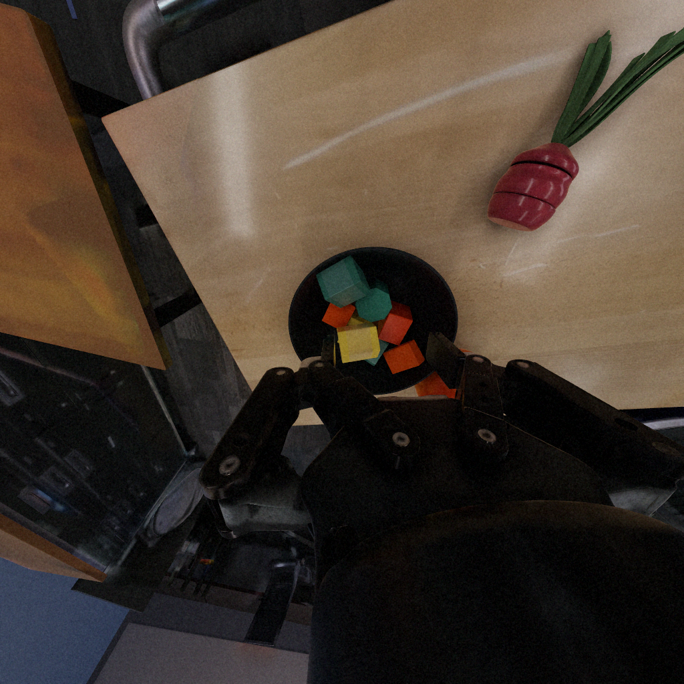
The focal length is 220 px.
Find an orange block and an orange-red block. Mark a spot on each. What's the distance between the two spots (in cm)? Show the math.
Orange block: pixel (396, 360), depth ≈ 25.8 cm
Orange-red block: pixel (401, 322), depth ≈ 23.9 cm
Offset across the image ≈ 4.3 cm
Depth offset = 25.8 − 23.9 = 1.9 cm
Total distance = √(offset across the image² + depth offset²) = √(4.3² + 1.9²) = 4.7 cm
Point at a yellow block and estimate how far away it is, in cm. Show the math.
Position in the image: (352, 350)
Edges: (339, 345), (378, 338)
Span in pixels = √((378 − 339)² + (345 − 338)²) = 40 px
Physical span ≈ 4.1 cm
Depth = focal length × physical span / span in pixels = 220 × 4.1 / 40 = 22.5 cm
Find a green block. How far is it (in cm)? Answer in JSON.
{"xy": [334, 278], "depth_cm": 19.6}
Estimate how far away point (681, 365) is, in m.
0.28
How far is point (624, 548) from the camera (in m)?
0.03
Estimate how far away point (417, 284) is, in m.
0.24
